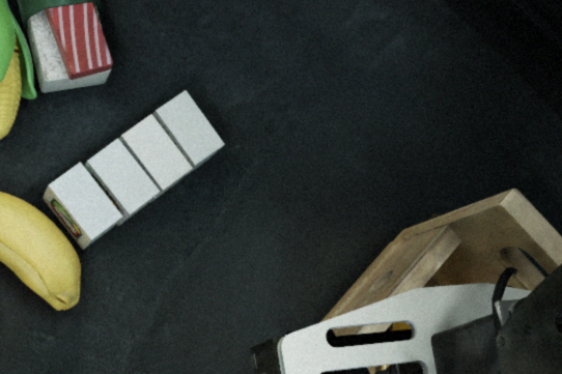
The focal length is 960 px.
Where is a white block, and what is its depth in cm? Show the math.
Pixel: (81, 198)
Endpoints: (59, 177), (103, 234)
Apparent span = √((103 - 59)² + (234 - 177)²) = 72 px
Actual span ≈ 3.6 cm
Depth = focal length × actual span / apparent span = 960 × 3.6 / 72 = 48.0 cm
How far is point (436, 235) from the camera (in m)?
0.50
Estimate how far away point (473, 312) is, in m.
0.36
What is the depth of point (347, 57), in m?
0.57
